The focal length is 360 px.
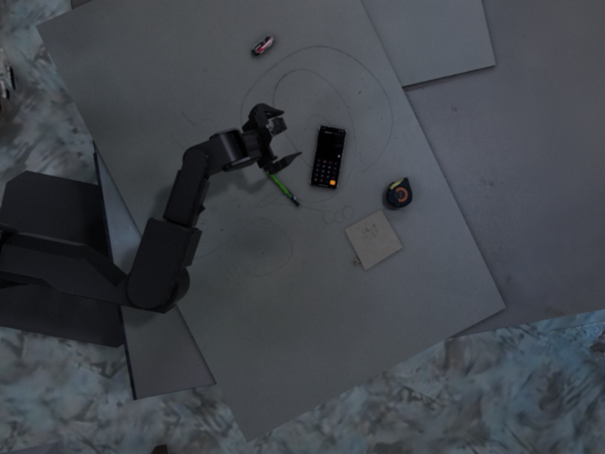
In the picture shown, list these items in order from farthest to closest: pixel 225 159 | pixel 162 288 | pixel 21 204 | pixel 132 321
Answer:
1. pixel 21 204
2. pixel 132 321
3. pixel 225 159
4. pixel 162 288

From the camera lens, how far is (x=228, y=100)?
968 millimetres

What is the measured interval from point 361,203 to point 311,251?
186 mm

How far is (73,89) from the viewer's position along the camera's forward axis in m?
0.950

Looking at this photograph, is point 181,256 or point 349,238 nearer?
point 181,256

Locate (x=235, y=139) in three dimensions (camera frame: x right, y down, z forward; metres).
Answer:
(-0.139, -0.181, 0.753)

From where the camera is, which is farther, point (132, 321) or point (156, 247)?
point (132, 321)

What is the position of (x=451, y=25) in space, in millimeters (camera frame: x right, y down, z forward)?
(410, -556, 1005)

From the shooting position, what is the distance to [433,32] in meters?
1.002

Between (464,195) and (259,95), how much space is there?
62.0 cm

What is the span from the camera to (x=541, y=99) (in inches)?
40.07

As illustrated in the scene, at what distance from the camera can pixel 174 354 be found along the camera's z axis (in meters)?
0.958

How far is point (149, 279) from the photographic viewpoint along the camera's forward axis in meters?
0.678

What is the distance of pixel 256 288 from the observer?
3.156 ft

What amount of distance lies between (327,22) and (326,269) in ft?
2.190

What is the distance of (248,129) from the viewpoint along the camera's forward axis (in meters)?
0.803

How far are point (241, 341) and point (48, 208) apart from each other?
1.015m
